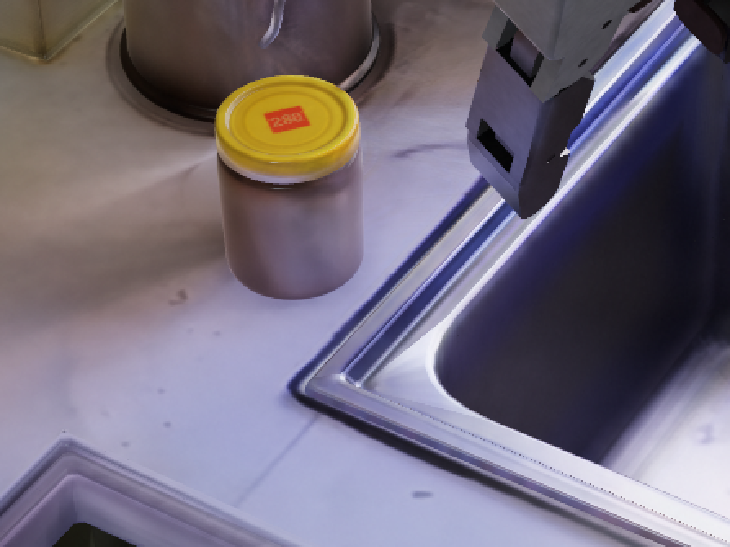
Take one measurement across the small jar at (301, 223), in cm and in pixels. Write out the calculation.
Actual size ≈ 6.5 cm
Edges: (223, 229), (363, 219)
Size in pixels = √((363 - 223)² + (229 - 219)²) = 140 px
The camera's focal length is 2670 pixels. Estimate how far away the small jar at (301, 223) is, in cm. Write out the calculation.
Depth = focal length · actual size / size in pixels = 2670 · 6.5 / 140 = 124.0 cm
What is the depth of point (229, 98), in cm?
123.0
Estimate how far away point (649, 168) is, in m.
1.402
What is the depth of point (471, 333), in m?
1.269
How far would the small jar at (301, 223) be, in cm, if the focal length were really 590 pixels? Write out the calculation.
Depth = focal length · actual size / size in pixels = 590 · 6.5 / 140 = 27.4 cm
